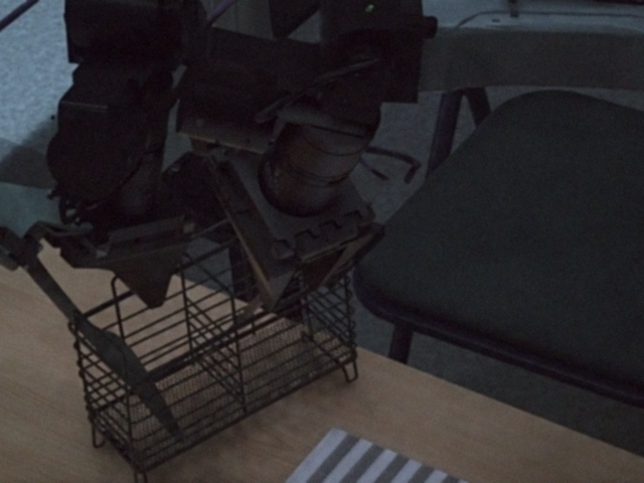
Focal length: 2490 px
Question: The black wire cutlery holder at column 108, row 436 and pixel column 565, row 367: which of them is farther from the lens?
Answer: Pixel column 565, row 367.

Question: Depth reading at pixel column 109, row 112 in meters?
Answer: 1.70 m.

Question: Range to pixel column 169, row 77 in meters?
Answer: 1.79 m.

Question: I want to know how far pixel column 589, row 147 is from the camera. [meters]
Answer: 2.47 m.

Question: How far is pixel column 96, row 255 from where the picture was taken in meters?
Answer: 1.79 m.

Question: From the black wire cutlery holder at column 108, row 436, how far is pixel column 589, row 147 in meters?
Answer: 0.75 m.

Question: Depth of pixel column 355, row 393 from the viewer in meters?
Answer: 1.97 m.

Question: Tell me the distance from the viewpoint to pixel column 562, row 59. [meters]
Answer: 1.59 m.

